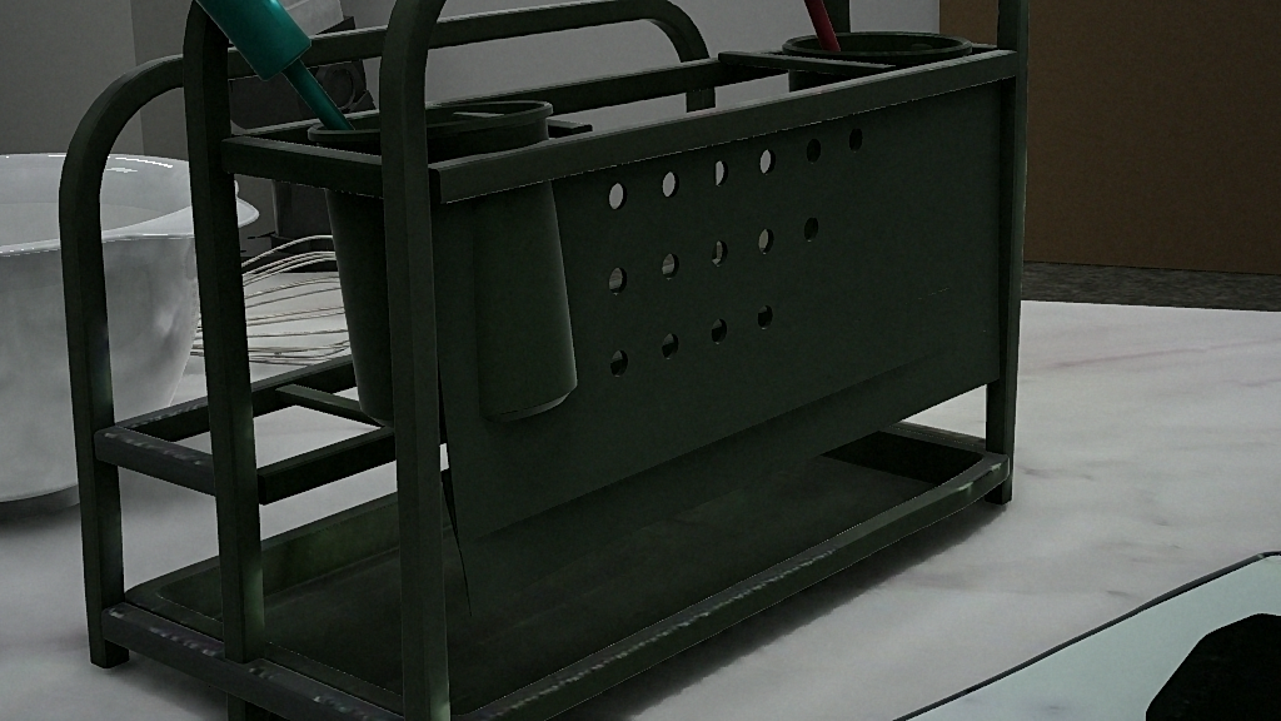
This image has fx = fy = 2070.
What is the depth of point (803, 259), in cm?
73.5
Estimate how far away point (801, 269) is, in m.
0.735
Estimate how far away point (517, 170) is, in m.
0.599
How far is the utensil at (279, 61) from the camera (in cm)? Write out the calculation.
Physical size ≈ 1.9 cm
Edge pixels: (260, 77), (308, 38)
Size in pixels = √((308 − 260)² + (77 − 38)²) = 62 px
Distance from the camera = focal length × physical size ÷ size in pixels = 2070 × 1.9 ÷ 62 = 63.4 cm
